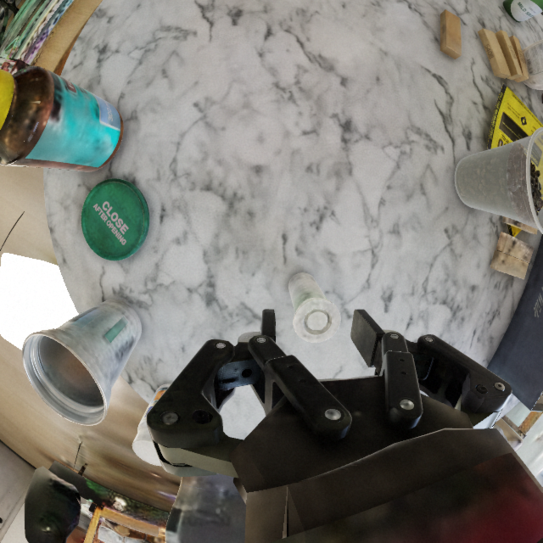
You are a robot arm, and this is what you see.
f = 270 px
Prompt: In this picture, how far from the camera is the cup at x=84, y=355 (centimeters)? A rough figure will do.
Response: 16cm

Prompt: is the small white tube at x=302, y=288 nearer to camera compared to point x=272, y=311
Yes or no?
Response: no

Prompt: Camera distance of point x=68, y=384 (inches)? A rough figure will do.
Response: 8in

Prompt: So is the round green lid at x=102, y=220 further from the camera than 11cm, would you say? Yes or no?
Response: yes

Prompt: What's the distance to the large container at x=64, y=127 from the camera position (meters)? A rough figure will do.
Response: 0.14m

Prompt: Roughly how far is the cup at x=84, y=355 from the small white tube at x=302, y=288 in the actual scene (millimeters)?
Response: 184mm

